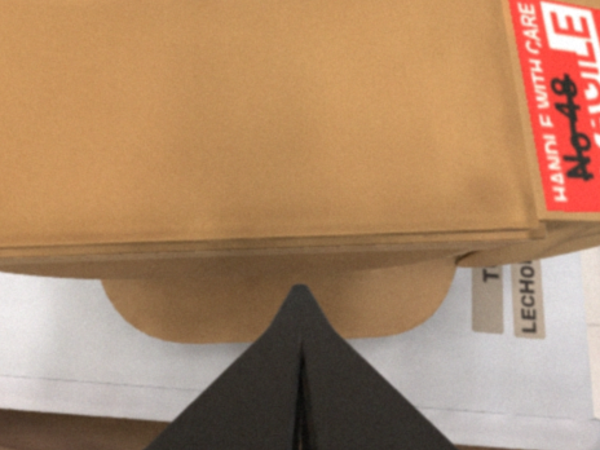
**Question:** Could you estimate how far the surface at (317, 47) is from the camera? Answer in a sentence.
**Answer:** In camera coordinates, the surface at (317, 47) has a depth of 0.120 meters.

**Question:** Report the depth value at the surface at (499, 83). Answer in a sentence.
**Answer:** From the viewpoint of this photo, the surface at (499, 83) is 0.116 meters away.

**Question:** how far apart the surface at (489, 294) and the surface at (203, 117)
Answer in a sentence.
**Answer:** The distance from the surface at (489, 294) to the surface at (203, 117) is 0.223 meters.

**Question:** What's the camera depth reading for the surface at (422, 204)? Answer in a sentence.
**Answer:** From the viewpoint of this photo, the surface at (422, 204) is 0.108 meters away.

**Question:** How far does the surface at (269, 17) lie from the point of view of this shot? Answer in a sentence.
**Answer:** The surface at (269, 17) lies at roughly 0.122 meters from the camera.

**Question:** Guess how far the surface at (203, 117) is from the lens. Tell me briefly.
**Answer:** The surface at (203, 117) sits 0.114 meters from the camera.

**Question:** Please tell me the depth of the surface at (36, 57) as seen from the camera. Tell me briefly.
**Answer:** The depth at the surface at (36, 57) is 0.117 meters.

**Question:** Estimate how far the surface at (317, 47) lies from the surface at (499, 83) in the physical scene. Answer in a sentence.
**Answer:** The distance separating the surface at (499, 83) and the surface at (317, 47) is roughly 0.061 meters.

